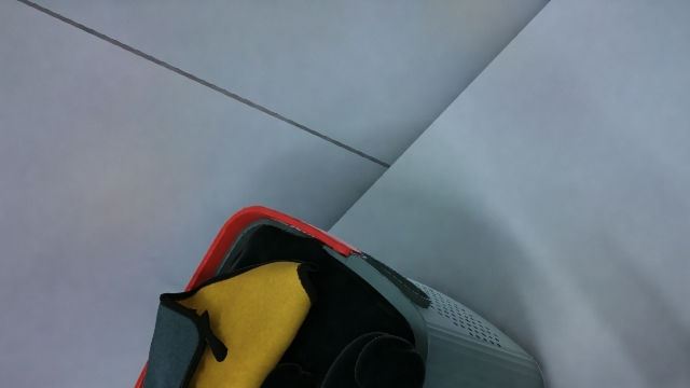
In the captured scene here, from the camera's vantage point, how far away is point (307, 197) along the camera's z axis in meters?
1.08

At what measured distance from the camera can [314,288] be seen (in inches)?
32.99

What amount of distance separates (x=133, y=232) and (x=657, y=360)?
0.48 metres

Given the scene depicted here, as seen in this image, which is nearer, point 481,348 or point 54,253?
point 481,348

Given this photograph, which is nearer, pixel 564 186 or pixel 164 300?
pixel 164 300

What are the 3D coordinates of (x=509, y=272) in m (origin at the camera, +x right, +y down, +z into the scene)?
(0.146, 0.069, 0.959)

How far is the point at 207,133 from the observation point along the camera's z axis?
959 mm

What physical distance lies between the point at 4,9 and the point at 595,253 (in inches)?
20.06

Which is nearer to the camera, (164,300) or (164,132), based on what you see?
(164,300)

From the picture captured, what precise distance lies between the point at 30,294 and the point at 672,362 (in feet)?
1.89

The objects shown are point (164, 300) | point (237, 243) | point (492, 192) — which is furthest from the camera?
point (492, 192)

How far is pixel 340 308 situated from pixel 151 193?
0.26 metres

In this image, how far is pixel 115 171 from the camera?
0.95 meters

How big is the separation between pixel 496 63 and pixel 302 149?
203mm

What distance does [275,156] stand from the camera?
1018mm

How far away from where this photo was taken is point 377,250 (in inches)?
42.01

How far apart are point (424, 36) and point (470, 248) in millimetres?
200

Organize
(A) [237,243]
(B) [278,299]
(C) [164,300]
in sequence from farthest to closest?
(A) [237,243], (C) [164,300], (B) [278,299]

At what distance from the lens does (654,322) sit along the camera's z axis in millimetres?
857

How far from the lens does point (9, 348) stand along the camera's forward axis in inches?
41.47

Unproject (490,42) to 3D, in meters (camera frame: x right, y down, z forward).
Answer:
(0.139, -0.145, 1.034)

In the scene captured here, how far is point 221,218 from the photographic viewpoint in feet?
3.43

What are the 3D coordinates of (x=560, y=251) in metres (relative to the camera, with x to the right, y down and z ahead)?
(0.186, 0.050, 0.931)
